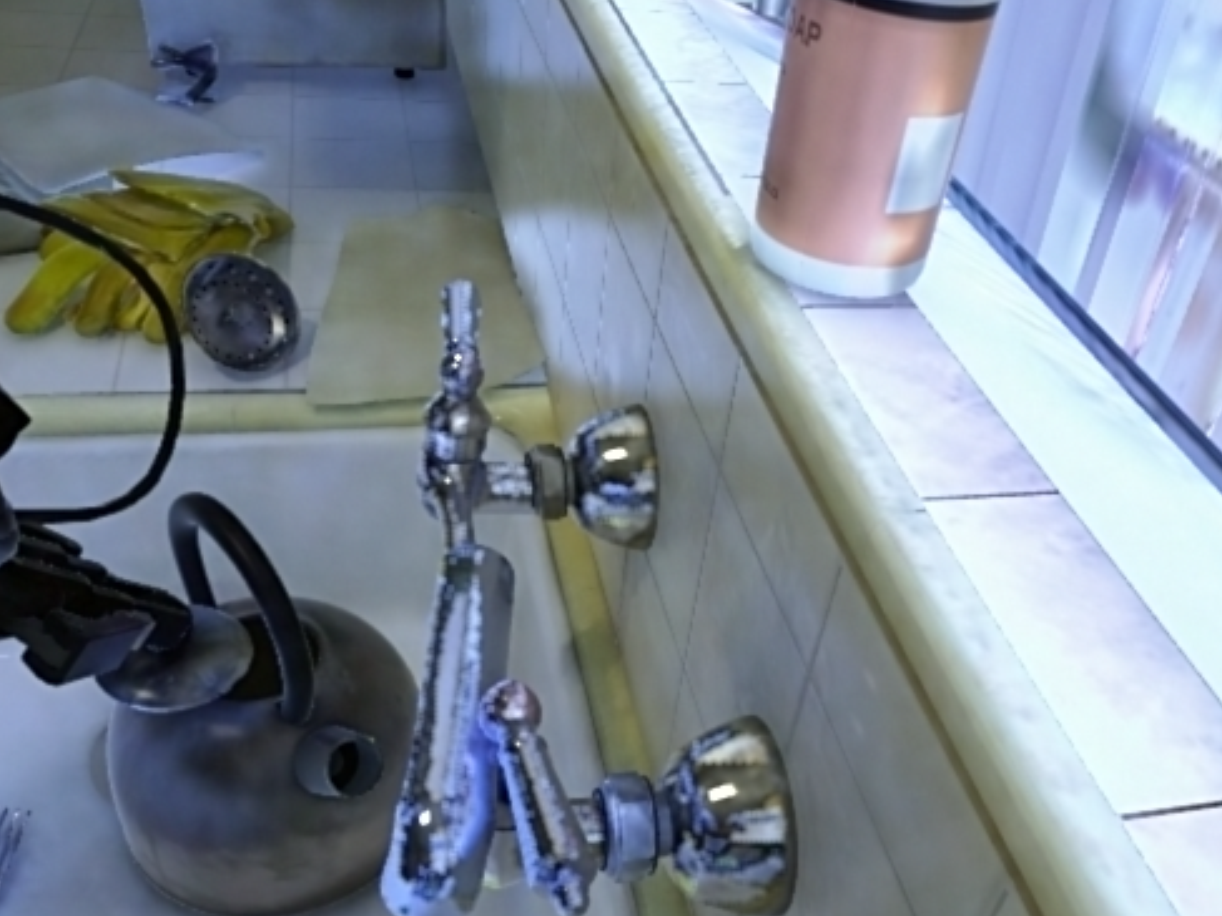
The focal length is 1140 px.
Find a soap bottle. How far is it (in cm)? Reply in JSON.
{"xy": [904, 51], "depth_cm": 34.8}
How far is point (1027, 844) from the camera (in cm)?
24.9
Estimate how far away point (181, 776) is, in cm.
62.8
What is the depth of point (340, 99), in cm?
118.4
